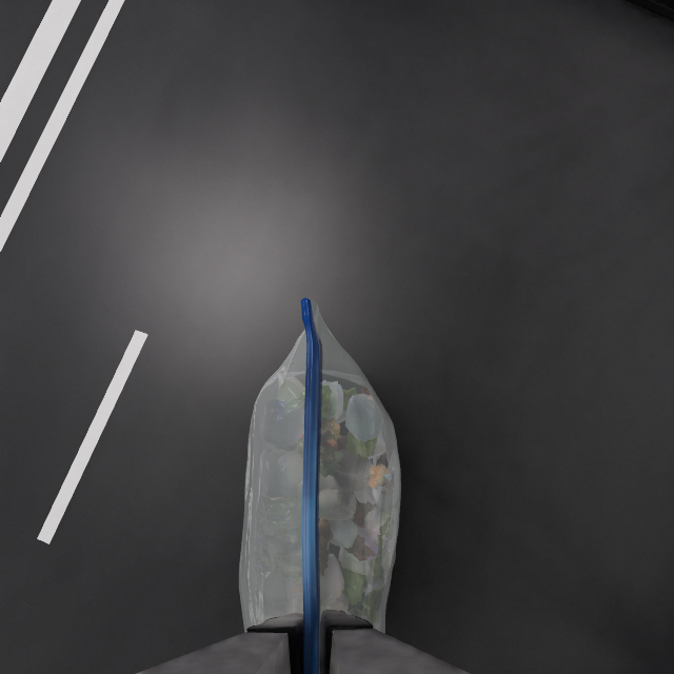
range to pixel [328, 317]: 11 inches
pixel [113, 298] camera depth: 11 inches
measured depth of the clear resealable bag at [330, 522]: 6 inches
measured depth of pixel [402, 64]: 11 inches
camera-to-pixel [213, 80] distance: 11 inches
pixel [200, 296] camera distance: 11 inches
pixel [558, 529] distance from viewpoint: 11 inches
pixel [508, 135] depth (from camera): 11 inches
